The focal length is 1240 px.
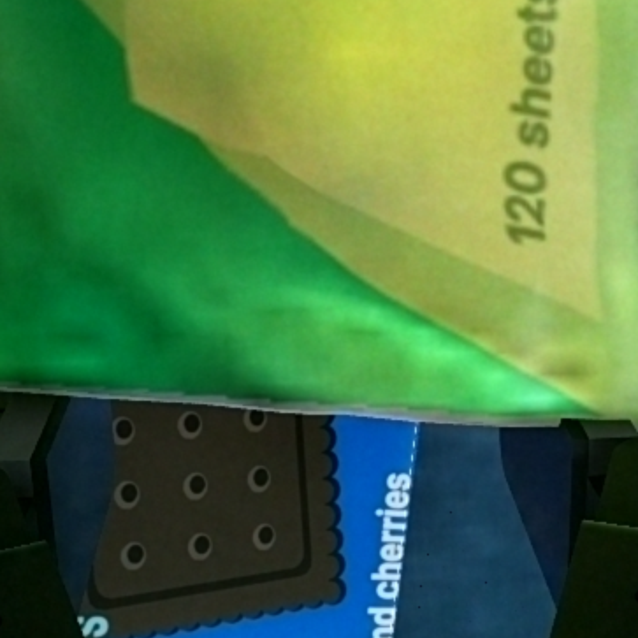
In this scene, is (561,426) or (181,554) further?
(181,554)

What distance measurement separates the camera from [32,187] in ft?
0.403

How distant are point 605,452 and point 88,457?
0.192 feet

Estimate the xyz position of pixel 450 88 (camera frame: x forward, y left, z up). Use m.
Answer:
(0.120, -0.013, 0.022)

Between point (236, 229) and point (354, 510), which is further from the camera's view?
point (354, 510)

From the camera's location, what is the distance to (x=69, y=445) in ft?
0.433

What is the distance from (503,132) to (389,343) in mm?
24

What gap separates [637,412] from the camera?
0.409 feet

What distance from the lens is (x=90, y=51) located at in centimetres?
12.1

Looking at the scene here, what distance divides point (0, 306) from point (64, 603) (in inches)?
1.82

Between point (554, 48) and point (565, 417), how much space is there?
1.44 inches

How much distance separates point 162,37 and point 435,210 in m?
0.032

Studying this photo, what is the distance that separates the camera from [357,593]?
23.2 centimetres

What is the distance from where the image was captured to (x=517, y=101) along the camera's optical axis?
0.120 metres

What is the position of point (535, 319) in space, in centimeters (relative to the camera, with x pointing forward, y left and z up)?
(12.3, -2.1, 0.0)

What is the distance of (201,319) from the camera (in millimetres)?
125

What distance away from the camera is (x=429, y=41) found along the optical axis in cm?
11.9

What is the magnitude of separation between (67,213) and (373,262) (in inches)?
1.22

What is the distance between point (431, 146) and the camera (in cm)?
12.1

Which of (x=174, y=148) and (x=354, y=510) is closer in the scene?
(x=174, y=148)

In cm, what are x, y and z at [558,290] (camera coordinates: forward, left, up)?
(12.3, -2.4, 0.3)
